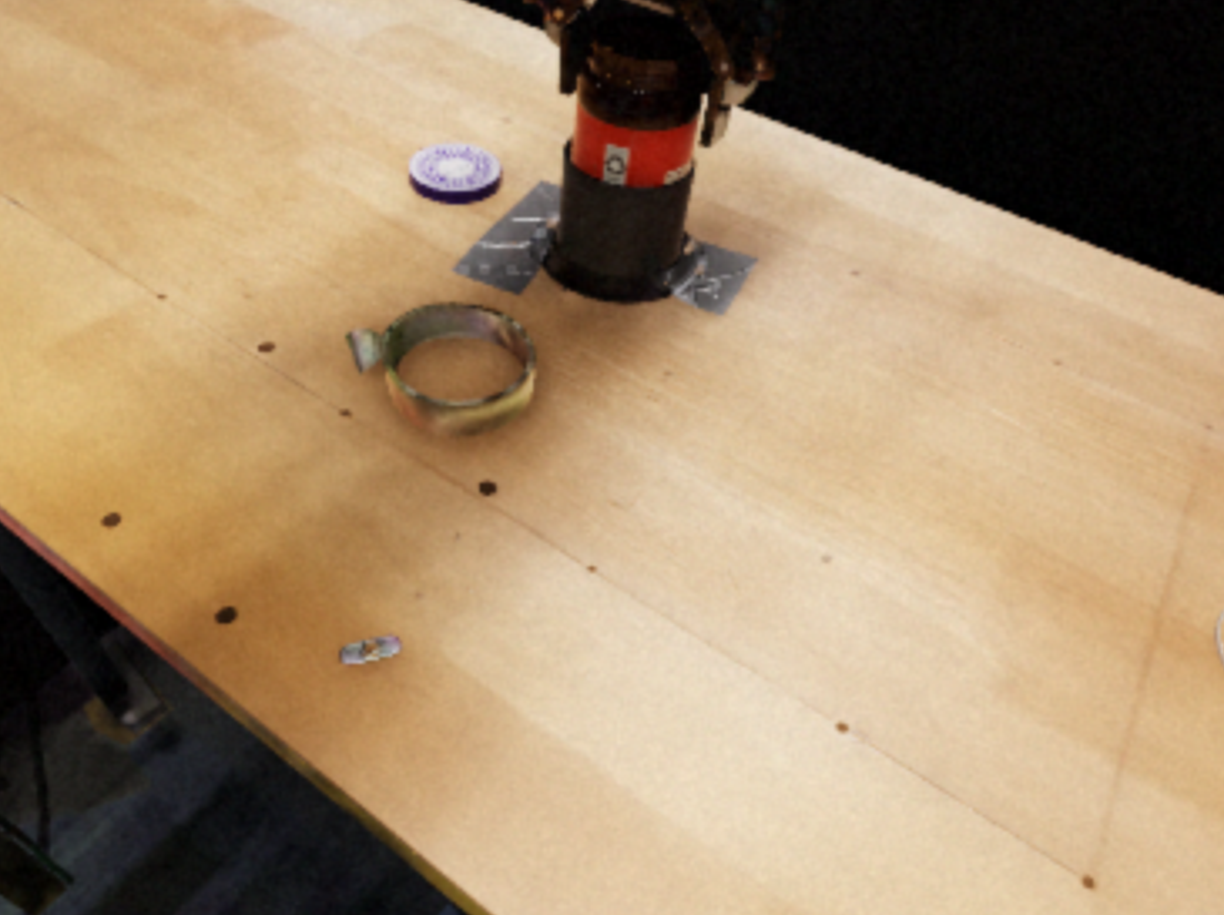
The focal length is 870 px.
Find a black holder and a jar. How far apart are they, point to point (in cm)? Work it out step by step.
Black holder: at (632, 246), depth: about 51.6 cm
Jar: at (655, 95), depth: about 45.5 cm
Offset in the image plane: about 6.2 cm
Depth offset = 51.6 - 45.5 = 6.1 cm
Total distance = sqrt(offset in the image plane^2 + depth offset^2) = sqrt(6.2^2 + 6.1^2) = 8.7 cm
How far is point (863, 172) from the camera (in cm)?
65.4
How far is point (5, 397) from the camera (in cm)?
44.2
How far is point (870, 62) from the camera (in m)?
0.83
